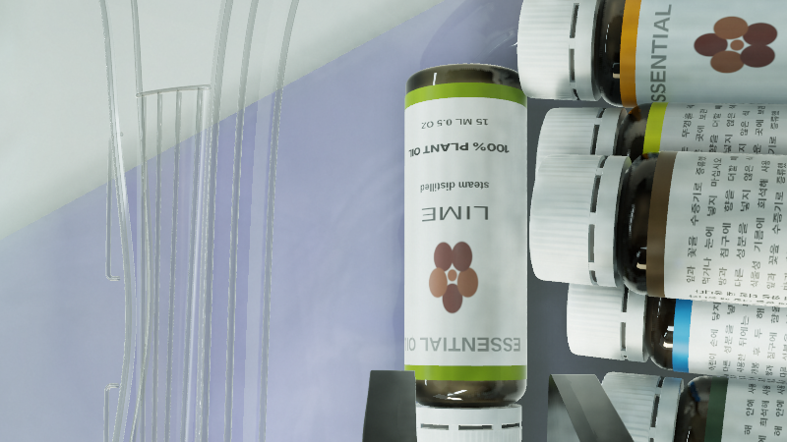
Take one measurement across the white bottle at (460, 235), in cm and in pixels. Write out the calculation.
Actual size ≈ 2.3 cm
Edges: (404, 235), (527, 235)
Size in pixels = 527 - 404 = 123 px
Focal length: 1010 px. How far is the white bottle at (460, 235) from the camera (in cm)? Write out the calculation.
Distance from the camera = focal length * actual size / size in pixels = 1010 * 2.3 / 123 = 18.9 cm
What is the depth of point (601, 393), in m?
0.15
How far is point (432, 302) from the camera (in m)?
0.19
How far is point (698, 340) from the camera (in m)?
0.17
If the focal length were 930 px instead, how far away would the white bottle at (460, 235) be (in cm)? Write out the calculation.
Distance from the camera = focal length * actual size / size in pixels = 930 * 2.3 / 123 = 17.4 cm
